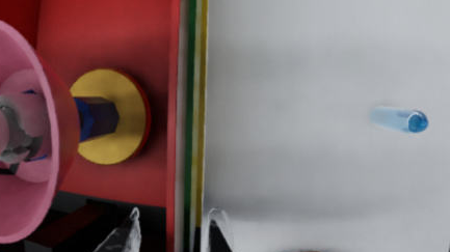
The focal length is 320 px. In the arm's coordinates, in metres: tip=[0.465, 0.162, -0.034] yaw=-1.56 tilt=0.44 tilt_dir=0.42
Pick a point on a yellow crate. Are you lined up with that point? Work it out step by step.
Yellow crate: at (199, 203)
Spot straight below the gripper: (179, 217)
Error right in the image ≈ 0.002 m
Error up in the image ≈ -0.003 m
Image right, in the arm's axes = (cos(yaw), sin(yaw)) = (cos(-1.56), sin(-1.56)) = (0.011, -1.000)
Image up, in the arm's axes = (-sin(yaw), cos(yaw)) = (1.000, 0.011)
Move = error right × image right + error up × image up = 0.002 × (0.011, -1.000) + (-0.003) × (1.000, 0.011) = (-0.003, -0.002) m
New position = tip + move = (0.465, 0.162) + (-0.003, -0.002) = (0.462, 0.160) m
Length of the move = √((-0.003)² + (-0.002)²) = 0.004 m
Lined up (within 0.02 m)? 0.004 < 0.02, so yes
